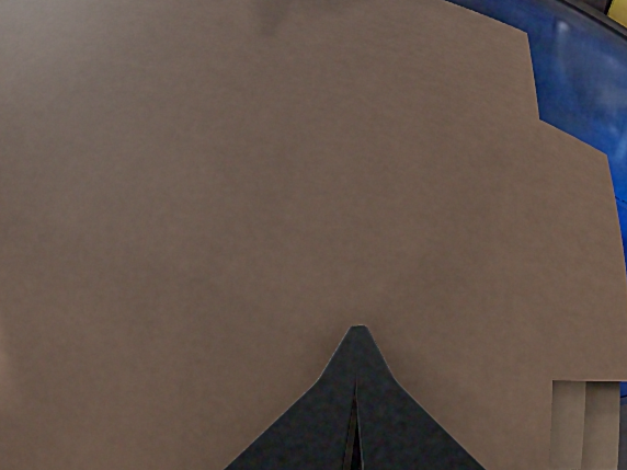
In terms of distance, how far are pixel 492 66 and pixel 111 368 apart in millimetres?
200

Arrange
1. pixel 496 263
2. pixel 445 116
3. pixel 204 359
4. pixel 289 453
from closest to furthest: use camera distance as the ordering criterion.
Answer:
pixel 289 453
pixel 204 359
pixel 496 263
pixel 445 116

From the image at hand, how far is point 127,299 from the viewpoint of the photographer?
0.118 meters

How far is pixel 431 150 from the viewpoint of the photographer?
157 mm

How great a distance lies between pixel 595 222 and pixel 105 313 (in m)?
0.178

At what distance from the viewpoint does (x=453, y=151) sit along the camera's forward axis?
15.8 cm

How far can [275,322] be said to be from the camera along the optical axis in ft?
0.392

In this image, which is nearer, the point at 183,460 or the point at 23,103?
the point at 183,460

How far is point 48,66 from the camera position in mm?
159

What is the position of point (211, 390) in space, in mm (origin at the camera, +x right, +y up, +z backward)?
(-28, -40, -109)

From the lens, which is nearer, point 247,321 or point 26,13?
point 247,321

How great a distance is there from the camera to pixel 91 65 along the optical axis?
160 mm

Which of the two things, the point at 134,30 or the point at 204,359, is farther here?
the point at 134,30

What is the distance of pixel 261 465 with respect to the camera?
0.178 feet

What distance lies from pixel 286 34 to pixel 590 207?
0.147 metres

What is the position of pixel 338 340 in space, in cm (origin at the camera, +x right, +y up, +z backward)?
(0.7, -2.9, -11.9)

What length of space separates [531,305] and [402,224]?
0.050 metres

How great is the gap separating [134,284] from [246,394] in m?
0.045

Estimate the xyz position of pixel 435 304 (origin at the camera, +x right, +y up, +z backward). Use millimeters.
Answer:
(36, -21, -127)

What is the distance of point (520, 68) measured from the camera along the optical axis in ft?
0.639

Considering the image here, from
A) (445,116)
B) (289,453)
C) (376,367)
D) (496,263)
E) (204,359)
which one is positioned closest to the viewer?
(289,453)

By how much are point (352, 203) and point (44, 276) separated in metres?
0.099

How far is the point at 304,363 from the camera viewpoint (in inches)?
4.52
